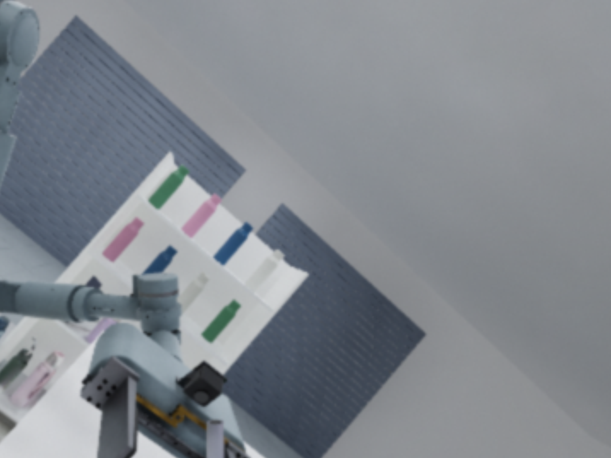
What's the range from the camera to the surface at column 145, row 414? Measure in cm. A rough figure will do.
That's 32 cm.

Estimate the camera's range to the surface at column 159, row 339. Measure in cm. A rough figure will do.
47 cm.

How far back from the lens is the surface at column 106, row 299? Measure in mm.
It's 530 mm away.

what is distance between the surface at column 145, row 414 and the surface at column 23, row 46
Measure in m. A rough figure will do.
My estimate is 0.52 m.

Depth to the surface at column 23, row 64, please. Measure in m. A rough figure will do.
About 0.56 m.

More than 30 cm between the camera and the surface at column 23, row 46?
Yes

